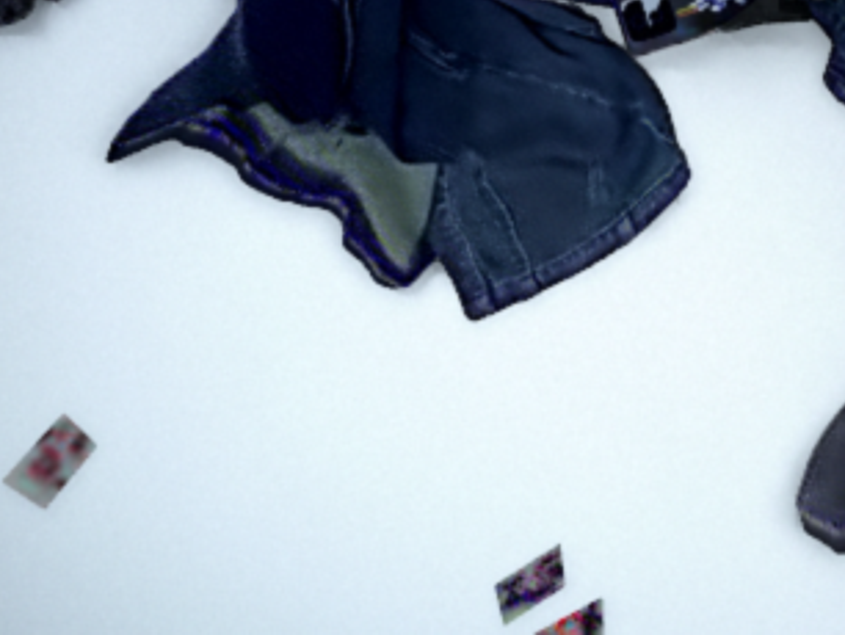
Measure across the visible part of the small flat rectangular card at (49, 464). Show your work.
Real size ~ 7.8 cm
Opposite edges: (22, 496), (79, 430)
Apparent size = sqrt((79 - 22)**2 + (496 - 430)**2) = 87 px
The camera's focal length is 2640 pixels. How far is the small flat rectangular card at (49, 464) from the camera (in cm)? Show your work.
Depth = focal length * real size / apparent size = 2640 * 7.8 / 87 = 236.7 cm
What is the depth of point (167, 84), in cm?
242.7
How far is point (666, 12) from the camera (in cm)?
239.1
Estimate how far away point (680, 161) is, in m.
2.431
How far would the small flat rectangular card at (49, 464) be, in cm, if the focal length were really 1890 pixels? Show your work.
Depth = focal length * real size / apparent size = 1890 * 7.8 / 87 = 169.4 cm
